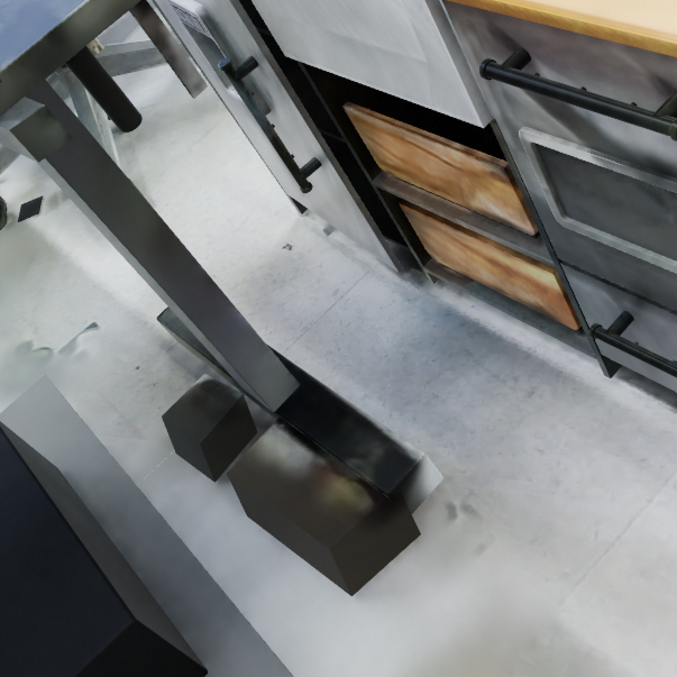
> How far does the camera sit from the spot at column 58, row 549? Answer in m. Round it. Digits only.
1.3
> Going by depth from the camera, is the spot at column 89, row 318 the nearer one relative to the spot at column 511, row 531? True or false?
false
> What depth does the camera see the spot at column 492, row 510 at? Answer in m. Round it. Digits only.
1.2
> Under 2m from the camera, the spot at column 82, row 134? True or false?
true
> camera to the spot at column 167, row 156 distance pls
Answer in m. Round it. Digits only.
2.0
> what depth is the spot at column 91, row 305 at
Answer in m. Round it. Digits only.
1.8
